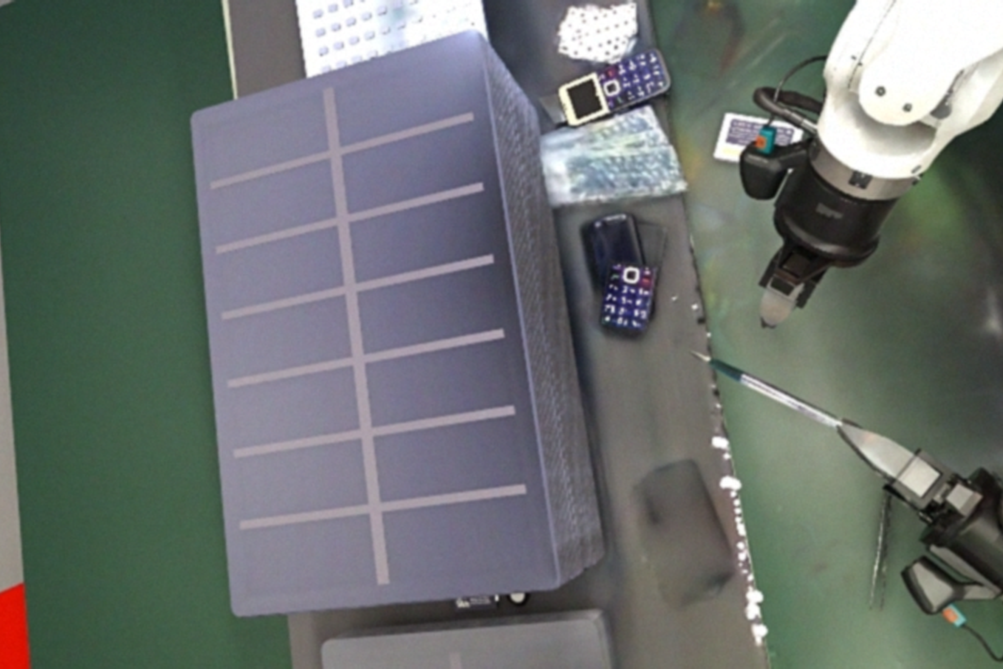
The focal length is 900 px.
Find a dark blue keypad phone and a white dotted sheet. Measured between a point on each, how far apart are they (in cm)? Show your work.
Dark blue keypad phone: at (624, 296), depth ≈ 98.1 cm
White dotted sheet: at (601, 47), depth ≈ 103.6 cm
Difference across the image ≈ 28.9 cm
Depth difference = 103.6 − 98.1 = 5.5 cm
Straight-line distance = √(difference across the image² + depth difference²) = √(28.9² + 5.5²) = 29.4 cm
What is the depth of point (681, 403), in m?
0.964
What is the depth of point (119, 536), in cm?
121.3
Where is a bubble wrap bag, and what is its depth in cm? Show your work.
Location: (633, 155)
Edge pixels: (542, 169), (671, 145)
Size in pixels = √((671 − 542)² + (169 − 145)²) = 131 px
Real size ≈ 14.5 cm
Distance from the camera = focal length × real size ÷ size in pixels = 900 × 14.5 ÷ 131 = 99.6 cm
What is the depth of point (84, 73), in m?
1.332
